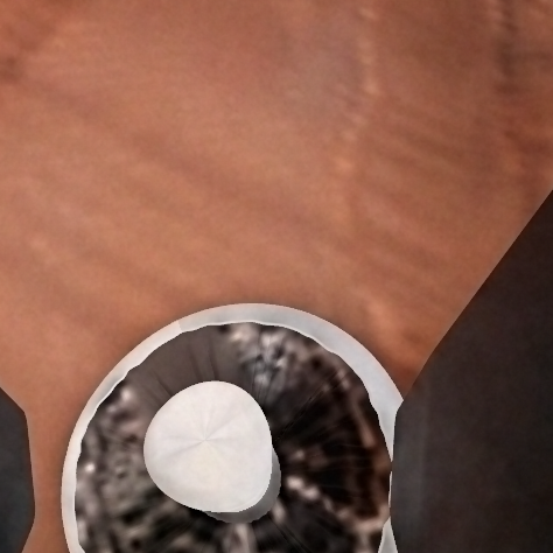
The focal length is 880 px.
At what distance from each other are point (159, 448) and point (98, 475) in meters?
0.021

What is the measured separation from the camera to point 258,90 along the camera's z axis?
0.149 metres

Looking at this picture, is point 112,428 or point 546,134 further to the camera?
point 546,134

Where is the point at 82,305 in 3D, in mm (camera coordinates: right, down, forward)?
(-30, 4, 135)

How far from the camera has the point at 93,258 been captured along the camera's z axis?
13.8 centimetres

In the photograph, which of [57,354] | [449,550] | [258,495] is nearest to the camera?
[449,550]

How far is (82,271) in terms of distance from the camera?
0.449ft

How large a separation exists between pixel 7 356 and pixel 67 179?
0.100 feet

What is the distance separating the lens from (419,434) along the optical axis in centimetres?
7.0

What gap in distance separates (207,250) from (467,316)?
0.281 ft

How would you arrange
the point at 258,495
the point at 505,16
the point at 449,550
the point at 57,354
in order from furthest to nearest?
the point at 505,16, the point at 57,354, the point at 258,495, the point at 449,550

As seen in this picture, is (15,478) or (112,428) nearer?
(15,478)

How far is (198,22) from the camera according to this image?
15.4cm

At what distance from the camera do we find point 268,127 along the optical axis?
0.146 meters

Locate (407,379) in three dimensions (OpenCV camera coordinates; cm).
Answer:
(2.0, 1.5, 13.2)

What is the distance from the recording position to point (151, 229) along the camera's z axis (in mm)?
140

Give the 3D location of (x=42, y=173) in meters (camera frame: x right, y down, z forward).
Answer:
(-0.038, -0.017, 0.143)

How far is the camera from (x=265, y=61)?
0.151 meters

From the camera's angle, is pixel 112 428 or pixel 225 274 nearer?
pixel 112 428

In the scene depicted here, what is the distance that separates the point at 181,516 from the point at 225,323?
0.082 feet

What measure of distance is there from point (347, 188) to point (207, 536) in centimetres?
6.1

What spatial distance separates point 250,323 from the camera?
0.378 ft

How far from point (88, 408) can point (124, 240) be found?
34mm
